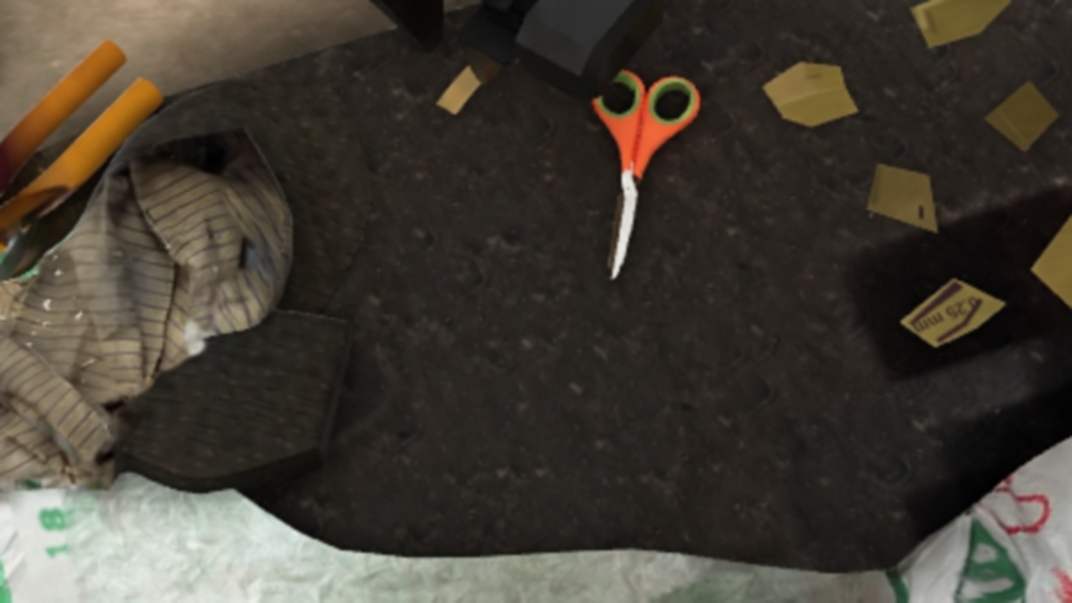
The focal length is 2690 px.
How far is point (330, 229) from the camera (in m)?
1.223
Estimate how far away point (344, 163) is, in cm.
124.6
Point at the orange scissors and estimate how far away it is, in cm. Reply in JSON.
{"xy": [659, 126], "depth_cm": 124.3}
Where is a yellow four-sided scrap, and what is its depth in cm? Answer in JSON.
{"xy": [901, 199], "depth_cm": 122.0}
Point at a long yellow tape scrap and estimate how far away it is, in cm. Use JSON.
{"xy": [929, 17], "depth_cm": 127.8}
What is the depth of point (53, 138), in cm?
133.5
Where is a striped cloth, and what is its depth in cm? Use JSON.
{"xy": [193, 254], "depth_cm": 117.6}
